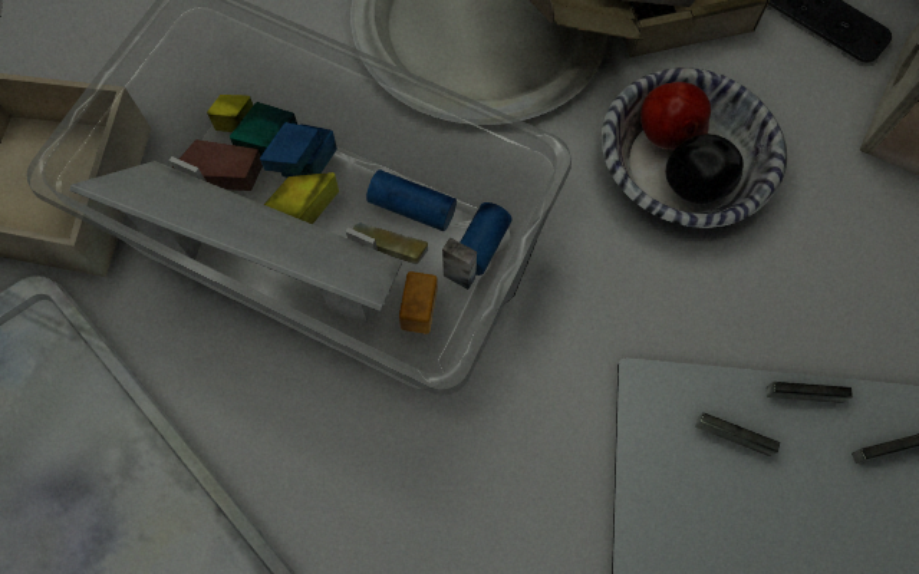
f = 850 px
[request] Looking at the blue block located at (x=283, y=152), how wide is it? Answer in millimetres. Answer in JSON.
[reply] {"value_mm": 32}
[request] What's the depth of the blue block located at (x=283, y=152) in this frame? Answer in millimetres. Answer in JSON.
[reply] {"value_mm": 676}
